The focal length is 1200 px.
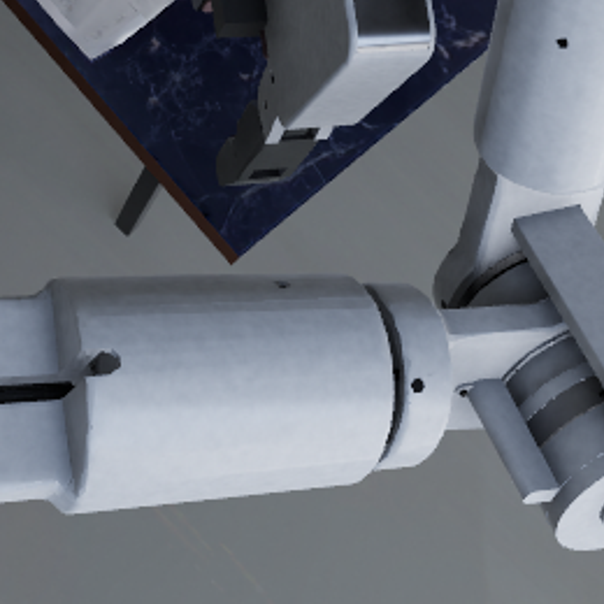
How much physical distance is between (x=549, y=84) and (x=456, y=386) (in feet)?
0.479

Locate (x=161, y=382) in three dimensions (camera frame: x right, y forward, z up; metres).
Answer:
(-0.052, 0.444, -0.030)

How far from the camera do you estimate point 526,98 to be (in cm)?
49.0

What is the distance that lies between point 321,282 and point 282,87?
145mm

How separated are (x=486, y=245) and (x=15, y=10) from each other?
0.572m

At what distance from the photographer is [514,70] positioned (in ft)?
1.600

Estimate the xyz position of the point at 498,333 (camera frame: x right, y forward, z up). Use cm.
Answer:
(8.7, 52.9, -1.4)

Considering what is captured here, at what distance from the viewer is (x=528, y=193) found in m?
0.550

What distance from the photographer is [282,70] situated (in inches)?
23.76

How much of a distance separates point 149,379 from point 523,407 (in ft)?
0.611

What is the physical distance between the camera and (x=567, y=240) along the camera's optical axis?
1.811ft

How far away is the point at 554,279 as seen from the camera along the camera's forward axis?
0.536 m

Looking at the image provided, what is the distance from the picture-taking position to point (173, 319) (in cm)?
45.7

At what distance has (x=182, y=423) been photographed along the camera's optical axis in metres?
0.449

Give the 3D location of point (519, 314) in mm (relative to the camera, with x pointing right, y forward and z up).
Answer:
(99, 540, -6)

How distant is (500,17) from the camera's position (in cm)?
48.6

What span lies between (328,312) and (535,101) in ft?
0.398
